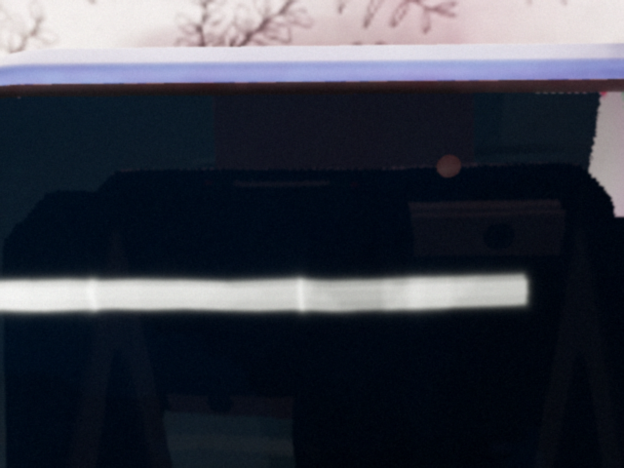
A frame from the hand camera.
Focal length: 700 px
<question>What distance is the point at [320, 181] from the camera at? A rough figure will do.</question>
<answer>5 cm</answer>
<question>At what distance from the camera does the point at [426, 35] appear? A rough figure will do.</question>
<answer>11 cm</answer>
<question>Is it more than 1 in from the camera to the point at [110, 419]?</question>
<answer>yes</answer>
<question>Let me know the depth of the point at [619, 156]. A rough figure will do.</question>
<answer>5 cm</answer>
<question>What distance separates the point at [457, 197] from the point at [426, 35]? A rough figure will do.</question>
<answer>7 cm</answer>
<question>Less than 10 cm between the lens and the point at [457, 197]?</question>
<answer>yes</answer>
